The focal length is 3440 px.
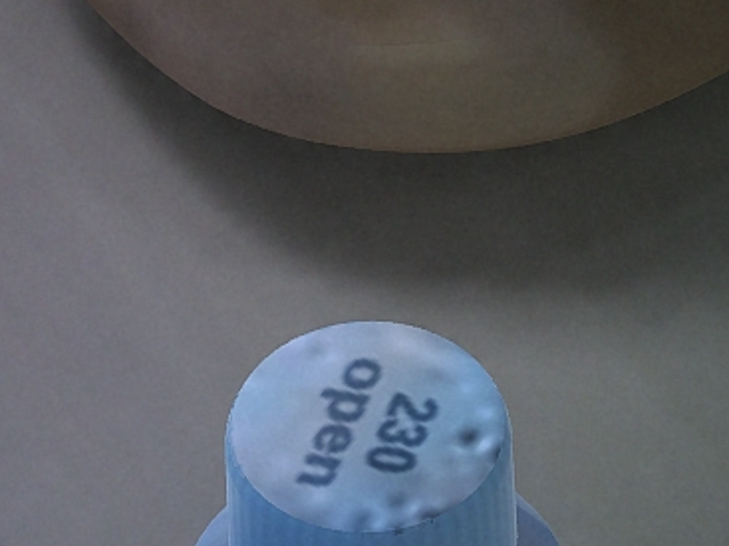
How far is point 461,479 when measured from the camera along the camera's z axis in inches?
15.17

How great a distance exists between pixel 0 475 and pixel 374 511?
0.771ft

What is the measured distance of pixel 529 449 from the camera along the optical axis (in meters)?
0.61

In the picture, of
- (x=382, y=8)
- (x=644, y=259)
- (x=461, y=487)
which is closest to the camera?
(x=461, y=487)

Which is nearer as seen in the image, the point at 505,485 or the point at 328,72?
the point at 505,485

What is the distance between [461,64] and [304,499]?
0.738 ft

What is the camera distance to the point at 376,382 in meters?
0.40

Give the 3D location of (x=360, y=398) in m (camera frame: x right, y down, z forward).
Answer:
(0.000, 0.014, 0.394)

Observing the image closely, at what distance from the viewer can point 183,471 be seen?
607 millimetres

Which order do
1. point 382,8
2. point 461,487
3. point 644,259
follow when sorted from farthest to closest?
1. point 644,259
2. point 382,8
3. point 461,487

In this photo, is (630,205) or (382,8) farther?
(630,205)

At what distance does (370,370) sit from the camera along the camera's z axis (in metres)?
0.40

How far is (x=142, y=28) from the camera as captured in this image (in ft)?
2.04

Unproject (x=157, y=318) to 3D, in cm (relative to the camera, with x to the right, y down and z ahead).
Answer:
(-3.8, 0.8, 63.2)

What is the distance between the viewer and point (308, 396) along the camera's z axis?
0.39 m

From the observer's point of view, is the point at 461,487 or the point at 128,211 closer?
the point at 461,487

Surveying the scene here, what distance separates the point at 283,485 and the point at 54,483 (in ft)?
0.74

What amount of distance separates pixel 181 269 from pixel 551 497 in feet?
0.28

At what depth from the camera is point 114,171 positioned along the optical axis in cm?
65.7

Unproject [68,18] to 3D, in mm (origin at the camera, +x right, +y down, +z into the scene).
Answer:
(-59, -51, 686)

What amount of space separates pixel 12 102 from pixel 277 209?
60 mm

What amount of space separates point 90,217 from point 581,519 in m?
0.12

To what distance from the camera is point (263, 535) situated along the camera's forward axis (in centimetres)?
38.8
